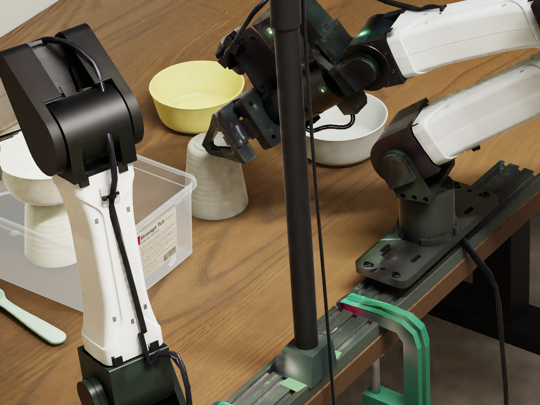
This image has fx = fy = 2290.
Input: Would you say point column 499, row 55 is behind point column 125, row 201, depth-wise, from the camera's view?
[a] Yes
[b] No
Output: [a] Yes
Input: What's the additional depth of point column 525, row 296 compared with point column 505, row 160?
[a] 0.92 metres
[b] 2.81 metres
[c] 1.34 metres
[d] 1.94 metres
Output: [a] 0.92 metres
Input: Need depth of point column 455, row 20 from the camera.
[a] 2.37 metres
[b] 12.87 metres
[c] 4.16 metres
[d] 7.32 metres
Output: [a] 2.37 metres
Input: Find the distance between point column 284, row 213 and the camera.
[a] 2.68 metres
[b] 1.52 metres
Output: [a] 2.68 metres
Input: Tell me the distance from the camera to point column 206, row 226.
[a] 1.53 metres
[b] 2.66 metres
Output: [b] 2.66 metres
Input: How far is point column 505, row 160 away from point column 455, row 20?
[a] 0.42 metres
[b] 0.24 metres
Output: [a] 0.42 metres
